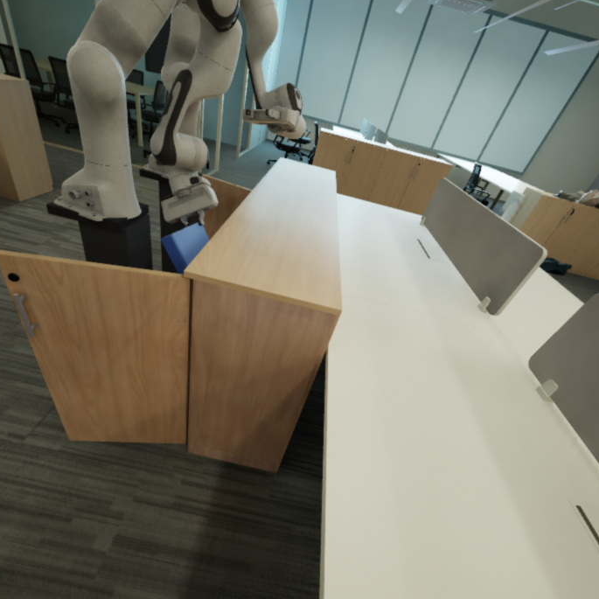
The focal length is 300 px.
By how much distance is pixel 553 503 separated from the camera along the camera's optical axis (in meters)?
0.644

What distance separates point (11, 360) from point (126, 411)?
834 mm

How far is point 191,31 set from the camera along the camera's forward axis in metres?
1.035

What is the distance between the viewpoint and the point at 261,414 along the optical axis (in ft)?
3.444

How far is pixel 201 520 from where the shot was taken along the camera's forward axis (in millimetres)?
1057

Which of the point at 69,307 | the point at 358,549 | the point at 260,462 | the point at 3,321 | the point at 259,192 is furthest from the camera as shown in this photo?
the point at 3,321

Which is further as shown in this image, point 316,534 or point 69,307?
point 316,534

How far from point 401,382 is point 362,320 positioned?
0.866ft

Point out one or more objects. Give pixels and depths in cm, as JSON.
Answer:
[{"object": "cabinet door", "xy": [138, 368], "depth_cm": 93.3}]

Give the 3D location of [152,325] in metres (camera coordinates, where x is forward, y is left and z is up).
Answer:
(0.843, 0.421, -0.077)

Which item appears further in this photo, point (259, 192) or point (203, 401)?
point (259, 192)

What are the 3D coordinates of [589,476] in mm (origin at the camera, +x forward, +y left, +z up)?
(727, -684, -420)

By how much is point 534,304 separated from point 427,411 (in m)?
1.110

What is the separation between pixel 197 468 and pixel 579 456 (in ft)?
4.063

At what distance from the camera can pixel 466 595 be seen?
469 mm

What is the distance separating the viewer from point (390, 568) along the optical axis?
473 millimetres

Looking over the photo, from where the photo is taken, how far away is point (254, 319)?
2.693 ft

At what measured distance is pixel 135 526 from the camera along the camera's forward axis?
994 mm
